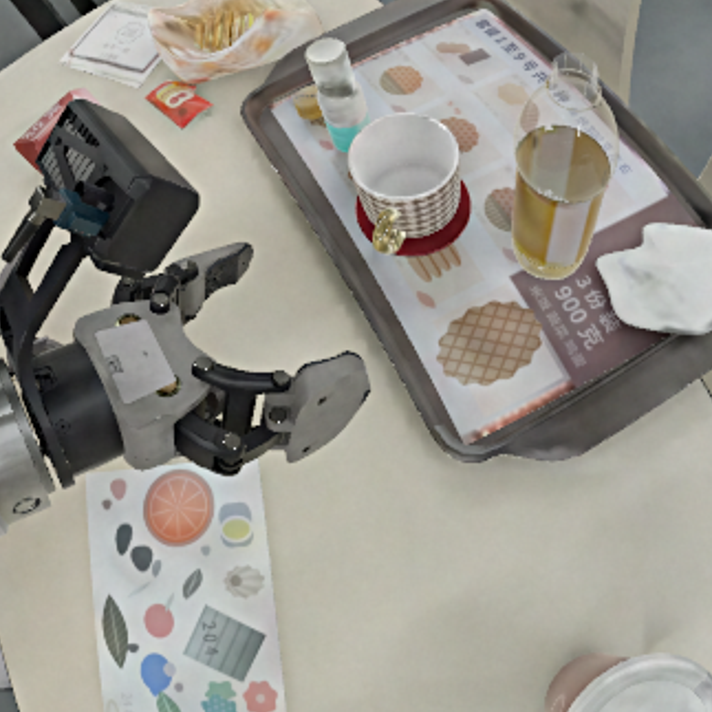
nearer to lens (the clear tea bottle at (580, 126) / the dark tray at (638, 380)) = clear tea bottle
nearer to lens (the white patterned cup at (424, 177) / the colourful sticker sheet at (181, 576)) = colourful sticker sheet
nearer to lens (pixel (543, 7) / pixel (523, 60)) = pixel (523, 60)
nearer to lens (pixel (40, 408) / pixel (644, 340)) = pixel (40, 408)
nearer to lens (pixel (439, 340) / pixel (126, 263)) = pixel (126, 263)
